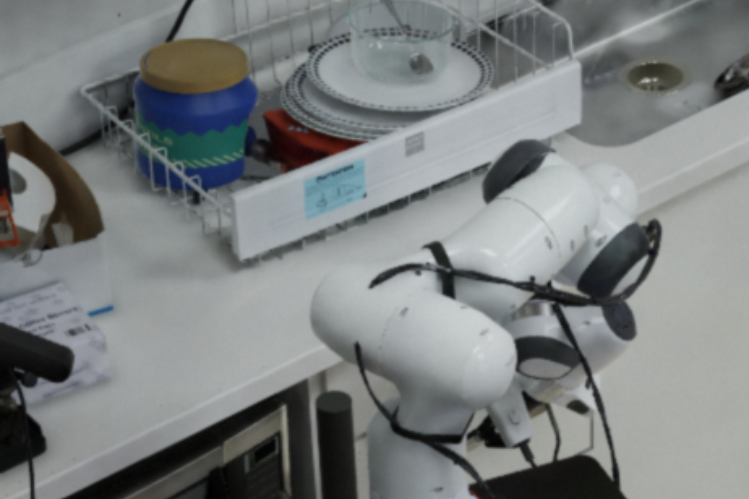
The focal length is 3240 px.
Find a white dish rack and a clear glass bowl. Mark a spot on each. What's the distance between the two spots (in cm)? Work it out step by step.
White dish rack: at (545, 114), depth: about 449.8 cm
Clear glass bowl: at (376, 55), depth: about 451.0 cm
Offset across the image: about 24.8 cm
Depth offset = 451.0 - 449.8 = 1.2 cm
Total distance = sqrt(offset across the image^2 + depth offset^2) = sqrt(24.8^2 + 1.2^2) = 24.8 cm
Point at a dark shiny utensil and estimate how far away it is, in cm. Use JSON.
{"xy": [725, 83], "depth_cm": 497.1}
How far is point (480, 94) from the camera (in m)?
4.693
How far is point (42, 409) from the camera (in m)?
4.084
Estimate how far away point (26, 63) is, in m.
4.490
